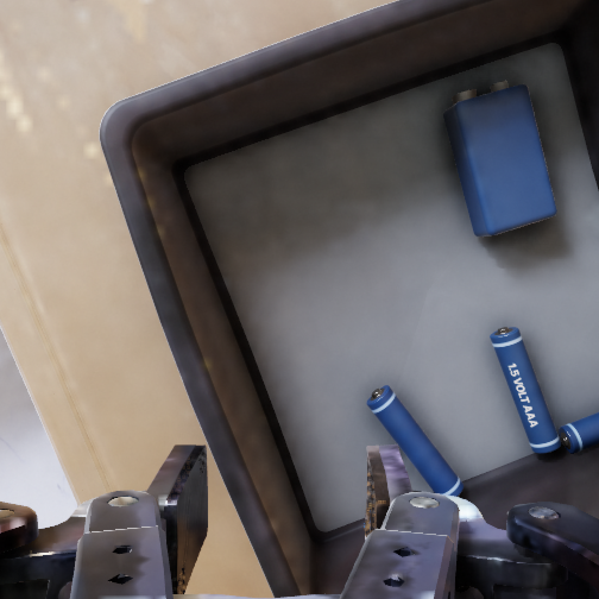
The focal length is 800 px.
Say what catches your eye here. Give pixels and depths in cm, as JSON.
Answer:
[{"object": "block battery", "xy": [503, 205], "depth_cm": 26.4}]

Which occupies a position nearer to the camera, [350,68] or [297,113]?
[350,68]

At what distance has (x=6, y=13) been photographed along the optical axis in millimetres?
263

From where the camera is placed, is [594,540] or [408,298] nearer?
[594,540]

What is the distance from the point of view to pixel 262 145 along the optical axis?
27.2 cm

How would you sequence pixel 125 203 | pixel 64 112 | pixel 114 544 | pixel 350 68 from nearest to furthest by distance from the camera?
pixel 114 544 → pixel 125 203 → pixel 350 68 → pixel 64 112

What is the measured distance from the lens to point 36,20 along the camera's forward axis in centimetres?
26.4

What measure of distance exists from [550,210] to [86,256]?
6.12 inches

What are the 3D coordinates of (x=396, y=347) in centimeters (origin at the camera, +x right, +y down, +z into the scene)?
(3.4, 1.7, 28.1)

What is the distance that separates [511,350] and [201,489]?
0.141 m

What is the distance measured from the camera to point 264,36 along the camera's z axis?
27.1 cm

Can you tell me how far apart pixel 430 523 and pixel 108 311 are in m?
0.173

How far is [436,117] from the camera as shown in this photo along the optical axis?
27.7 centimetres

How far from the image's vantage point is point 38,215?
0.267 meters

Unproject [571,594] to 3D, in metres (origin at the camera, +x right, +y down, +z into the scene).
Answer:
(0.045, 0.049, 0.130)

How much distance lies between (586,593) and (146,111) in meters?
0.160

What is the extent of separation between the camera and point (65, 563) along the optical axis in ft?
0.416

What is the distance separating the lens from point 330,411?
0.918ft
